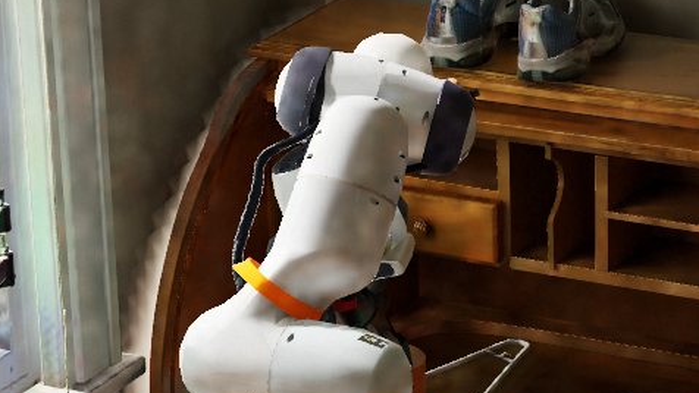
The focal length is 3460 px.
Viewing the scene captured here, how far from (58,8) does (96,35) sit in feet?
0.280

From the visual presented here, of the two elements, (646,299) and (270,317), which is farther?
(646,299)

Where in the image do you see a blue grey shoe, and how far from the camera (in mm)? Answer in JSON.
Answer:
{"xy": [569, 32], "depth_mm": 4303}

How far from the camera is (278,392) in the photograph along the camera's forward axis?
352.8 cm

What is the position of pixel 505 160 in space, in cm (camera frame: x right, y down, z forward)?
(20.1, -4.6, 444.1)

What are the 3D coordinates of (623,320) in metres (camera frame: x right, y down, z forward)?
(0.364, 0.165, 4.599)

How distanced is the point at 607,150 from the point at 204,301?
0.555 meters

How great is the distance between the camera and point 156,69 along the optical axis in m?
4.408

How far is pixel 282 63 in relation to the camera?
452.8 centimetres

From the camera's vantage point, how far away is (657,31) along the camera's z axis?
4.539m

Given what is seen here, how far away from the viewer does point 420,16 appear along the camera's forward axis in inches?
181.31

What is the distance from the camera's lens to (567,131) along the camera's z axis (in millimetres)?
4311

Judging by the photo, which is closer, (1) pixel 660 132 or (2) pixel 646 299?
(1) pixel 660 132

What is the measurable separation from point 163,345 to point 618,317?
63.1 cm

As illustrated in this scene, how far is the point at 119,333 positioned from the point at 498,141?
543mm

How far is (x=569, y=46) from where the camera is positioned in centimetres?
430.7

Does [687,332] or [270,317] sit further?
[687,332]

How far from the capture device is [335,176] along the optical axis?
11.735ft
